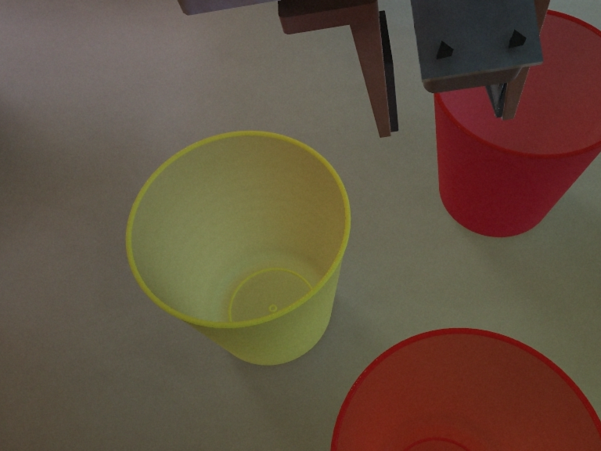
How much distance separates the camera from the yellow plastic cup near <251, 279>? 276 mm, roughly.
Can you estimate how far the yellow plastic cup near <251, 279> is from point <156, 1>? Approximately 208 mm.
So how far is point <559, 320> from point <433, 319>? They're about 55 mm apart.
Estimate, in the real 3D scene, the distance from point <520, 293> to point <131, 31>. I get 274 mm.
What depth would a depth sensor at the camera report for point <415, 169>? 298 mm, roughly.
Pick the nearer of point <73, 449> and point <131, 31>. Pretty sure it's point <73, 449>.
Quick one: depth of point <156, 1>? It's about 380 mm away.
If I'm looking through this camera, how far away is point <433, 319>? Roughly 258 mm.
